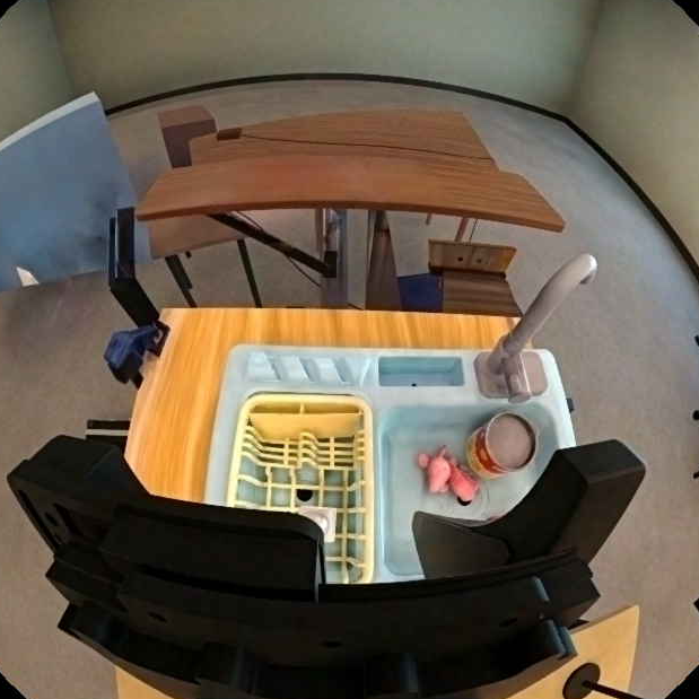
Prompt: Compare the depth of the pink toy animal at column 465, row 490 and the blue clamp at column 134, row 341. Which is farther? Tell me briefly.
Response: I'd go with the blue clamp.

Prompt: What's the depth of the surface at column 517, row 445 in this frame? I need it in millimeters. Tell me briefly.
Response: That's 310 mm.

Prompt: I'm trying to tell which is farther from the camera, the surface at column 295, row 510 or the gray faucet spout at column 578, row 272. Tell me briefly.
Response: That's the surface at column 295, row 510.

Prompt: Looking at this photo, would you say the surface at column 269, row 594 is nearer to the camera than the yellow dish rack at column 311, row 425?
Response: Yes.

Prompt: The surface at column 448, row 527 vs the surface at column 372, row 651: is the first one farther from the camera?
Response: Yes.

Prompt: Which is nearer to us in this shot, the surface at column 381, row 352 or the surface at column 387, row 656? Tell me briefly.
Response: The surface at column 387, row 656, it seems.

